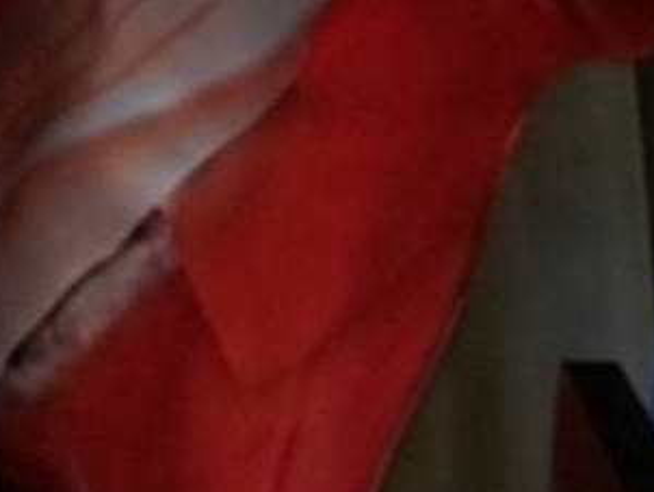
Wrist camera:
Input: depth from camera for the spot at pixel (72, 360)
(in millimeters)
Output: about 309 mm
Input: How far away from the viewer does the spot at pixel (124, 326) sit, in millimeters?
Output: about 303 mm
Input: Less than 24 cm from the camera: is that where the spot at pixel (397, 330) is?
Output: no
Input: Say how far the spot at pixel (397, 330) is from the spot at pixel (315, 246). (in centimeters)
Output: about 4.3 cm
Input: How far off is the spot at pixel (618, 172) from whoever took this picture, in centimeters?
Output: about 57.2 cm
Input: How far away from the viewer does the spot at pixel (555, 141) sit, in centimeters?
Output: about 41.6 cm
